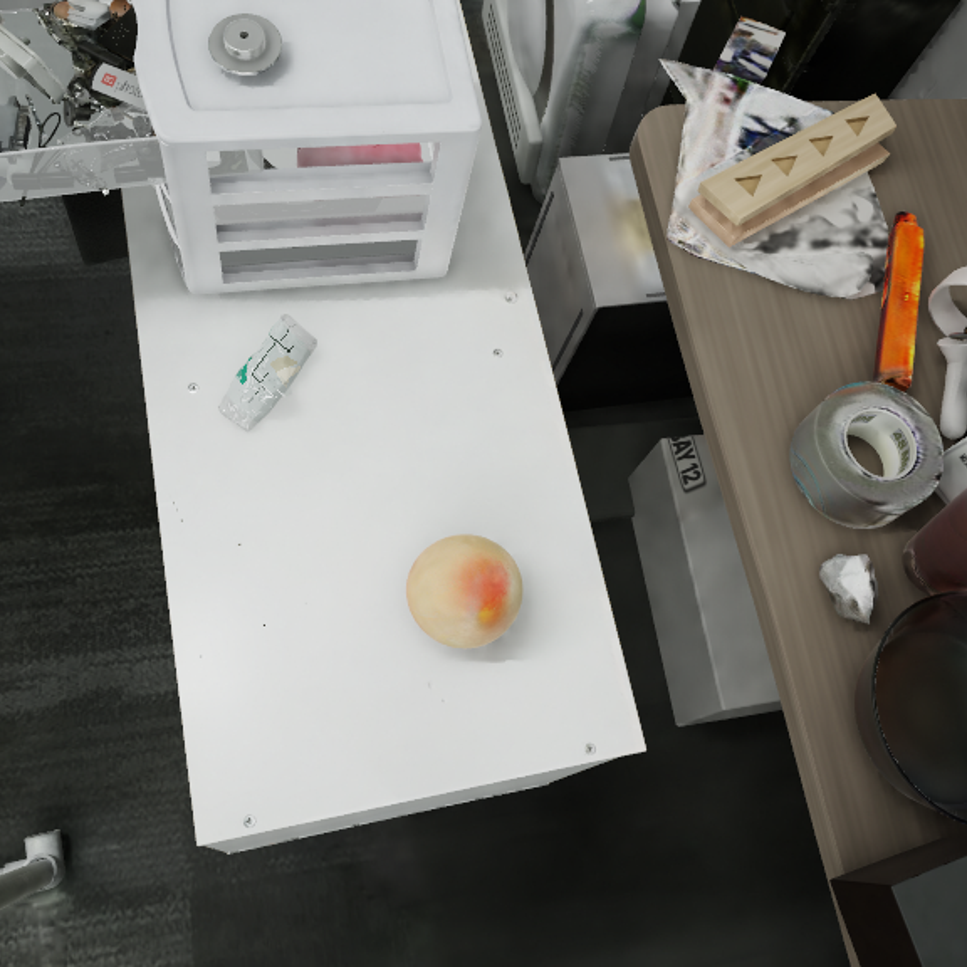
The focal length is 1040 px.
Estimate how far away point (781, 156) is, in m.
0.939
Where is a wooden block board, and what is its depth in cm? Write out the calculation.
Position in the image: (773, 173)
Endpoints: (702, 221), (891, 117)
Size in pixels = sqrt((891 - 702)^2 + (221 - 117)^2) = 216 px
Real size: about 20.7 cm
Depth = focal length * real size / size in pixels = 1040 * 20.7 / 216 = 99.7 cm
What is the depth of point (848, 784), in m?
0.797
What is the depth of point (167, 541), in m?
0.696
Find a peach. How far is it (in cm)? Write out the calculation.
Position in the image: (450, 578)
Endpoints: (424, 550), (505, 631)
Size in pixels = sqrt((505 - 424)^2 + (631 - 550)^2) = 115 px
Real size: about 7.3 cm
Depth = focal length * real size / size in pixels = 1040 * 7.3 / 115 = 66.0 cm
